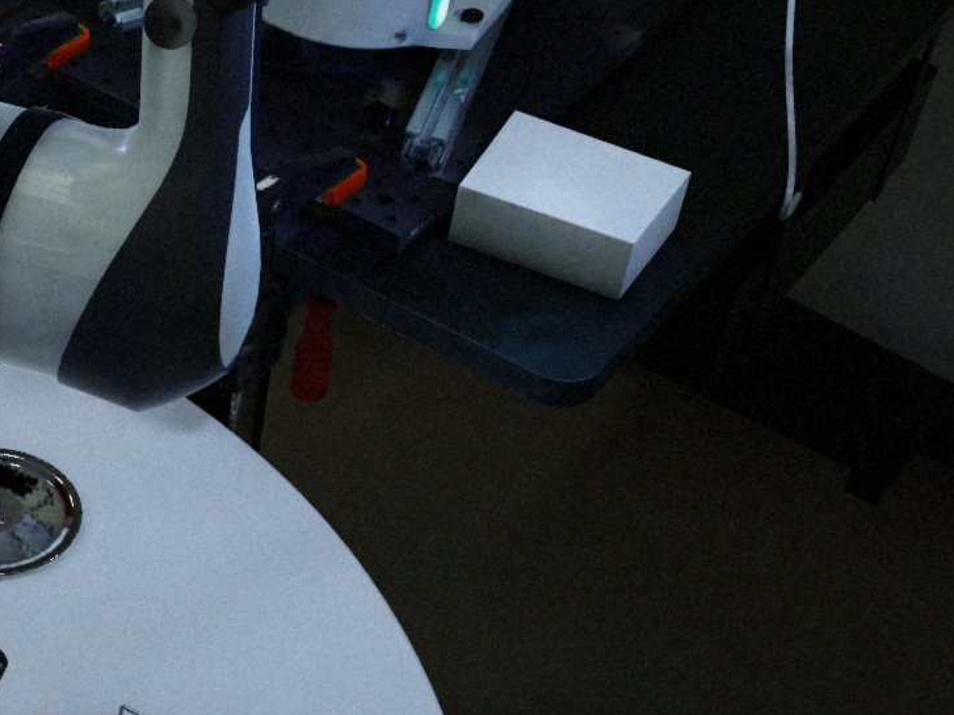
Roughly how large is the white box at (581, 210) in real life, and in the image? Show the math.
Actual size ≈ 12.2 cm
Opposite edges: (469, 170), (665, 240)
Size in the image = √((665 − 469)² + (240 − 170)²) = 208 px
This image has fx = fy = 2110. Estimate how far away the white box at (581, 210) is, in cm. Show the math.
Depth = focal length × actual size ÷ size in the image = 2110 × 12.2 ÷ 208 = 123.8 cm
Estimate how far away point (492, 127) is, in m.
1.279
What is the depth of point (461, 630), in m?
2.156
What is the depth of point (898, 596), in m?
2.271
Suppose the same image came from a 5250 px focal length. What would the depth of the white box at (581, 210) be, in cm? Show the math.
Depth = focal length × actual size ÷ size in the image = 5250 × 12.2 ÷ 208 = 307.9 cm
